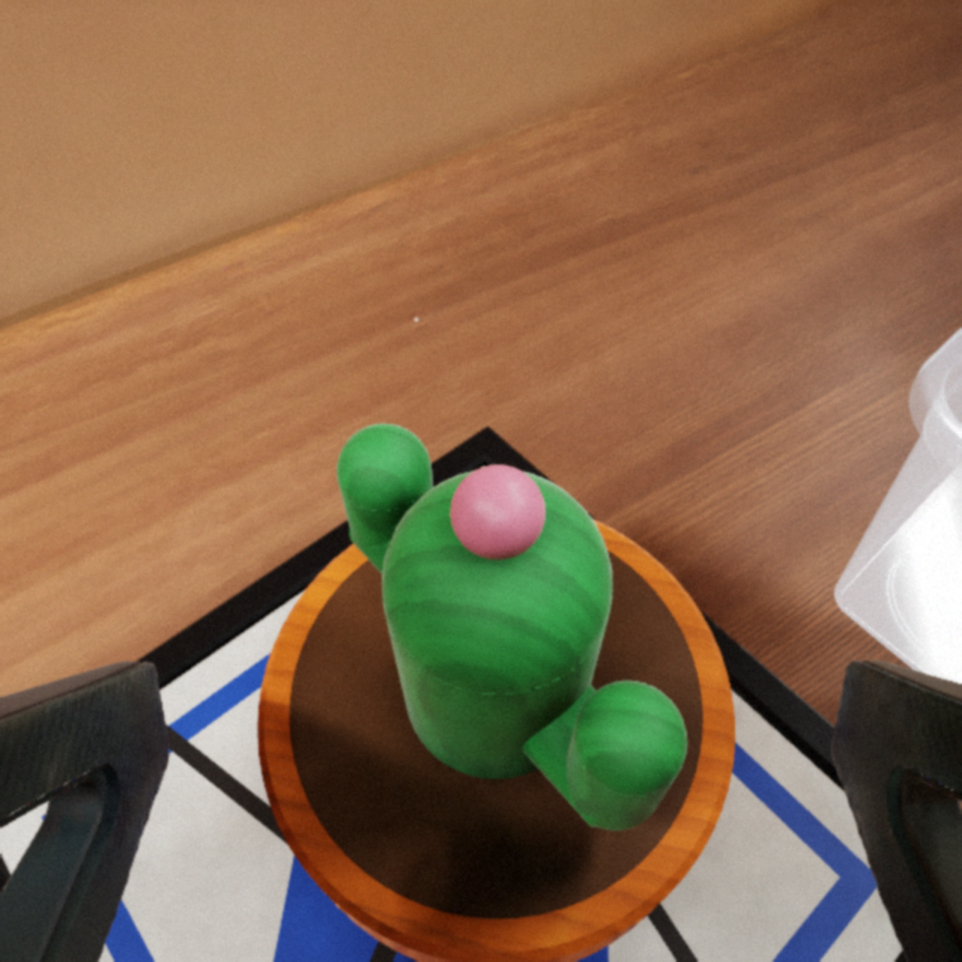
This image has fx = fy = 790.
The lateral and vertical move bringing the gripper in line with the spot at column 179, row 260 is 15 cm left and 3 cm up.
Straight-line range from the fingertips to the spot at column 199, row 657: 9 cm.
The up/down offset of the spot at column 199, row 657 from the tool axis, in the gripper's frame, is 3 cm down.
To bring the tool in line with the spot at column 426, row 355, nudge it left.
